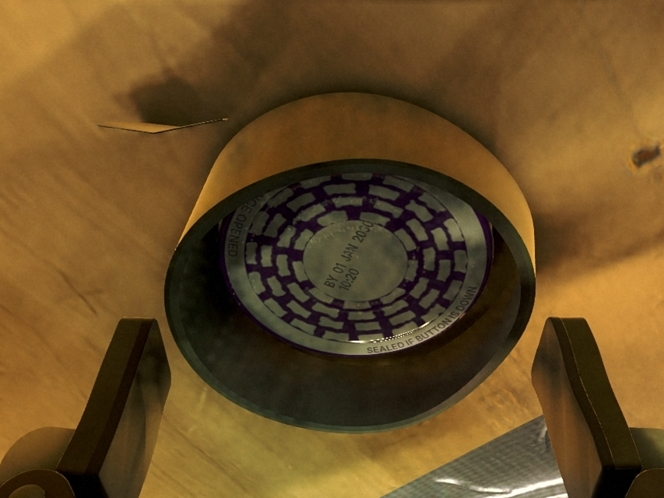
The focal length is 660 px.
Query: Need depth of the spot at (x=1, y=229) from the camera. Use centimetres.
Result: It's about 16.5cm away.
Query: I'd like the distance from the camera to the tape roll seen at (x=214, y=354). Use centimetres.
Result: 16.2cm from the camera.
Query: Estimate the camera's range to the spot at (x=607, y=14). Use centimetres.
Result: The spot at (x=607, y=14) sits about 12.7cm away.
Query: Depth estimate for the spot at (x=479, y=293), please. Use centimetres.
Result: About 16.2cm.
